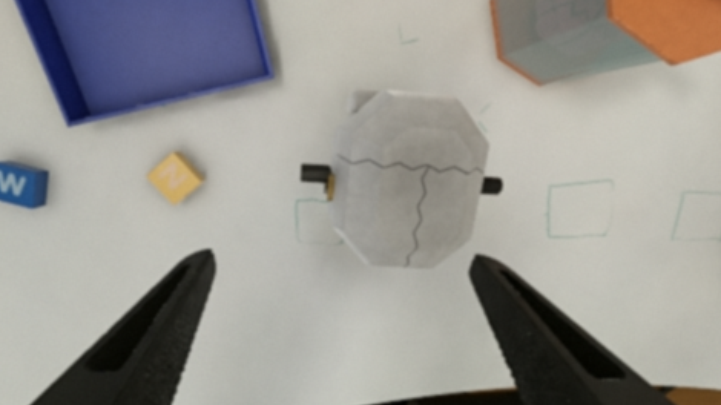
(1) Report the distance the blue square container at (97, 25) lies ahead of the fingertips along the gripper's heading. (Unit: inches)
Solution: about 7.2 in
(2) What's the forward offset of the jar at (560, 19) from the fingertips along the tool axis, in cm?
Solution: about 13.1 cm
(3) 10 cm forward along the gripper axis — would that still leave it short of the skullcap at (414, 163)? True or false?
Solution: false
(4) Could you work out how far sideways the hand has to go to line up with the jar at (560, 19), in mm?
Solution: 128 mm right
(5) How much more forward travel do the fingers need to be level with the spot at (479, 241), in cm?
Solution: about 15.4 cm
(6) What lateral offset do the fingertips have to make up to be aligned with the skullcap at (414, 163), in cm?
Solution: 3.7 cm right
